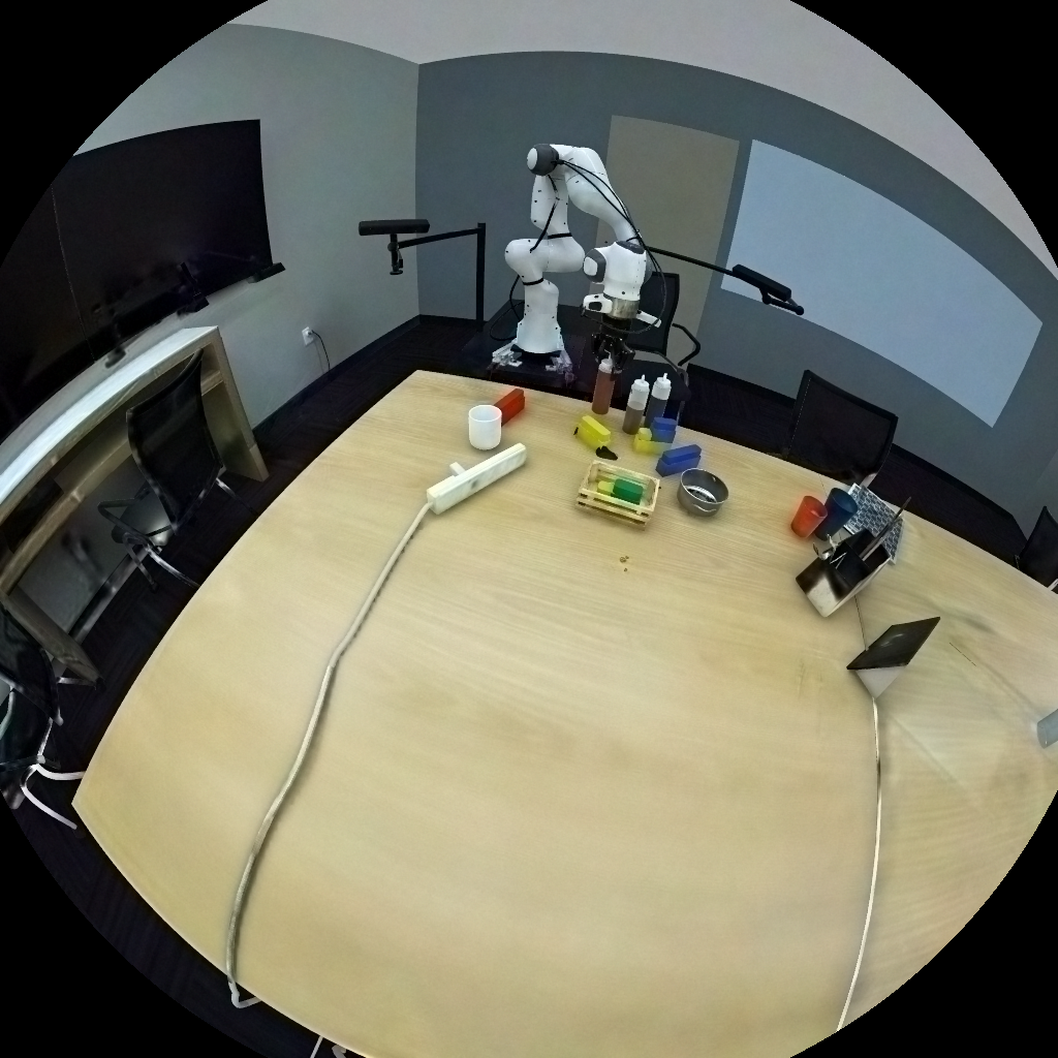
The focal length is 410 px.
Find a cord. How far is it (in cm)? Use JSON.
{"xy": [244, 880], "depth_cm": 30.7}
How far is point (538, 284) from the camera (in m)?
1.120
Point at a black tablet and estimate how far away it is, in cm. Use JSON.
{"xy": [868, 663], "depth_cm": 56.6}
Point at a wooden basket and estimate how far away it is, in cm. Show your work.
Position in the image: (588, 483)
Opposite edges: (581, 482), (654, 506)
Size in the image = √((654 - 581)² + (506 - 482)²) = 77 px
Physical size ≈ 15.8 cm
Distance from the camera = focal length × physical size / size in the image = 410 × 15.8 / 77 = 84.1 cm
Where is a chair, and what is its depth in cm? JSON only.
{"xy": [156, 426], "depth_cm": 86.8}
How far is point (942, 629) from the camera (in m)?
0.664
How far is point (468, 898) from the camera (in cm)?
36.5
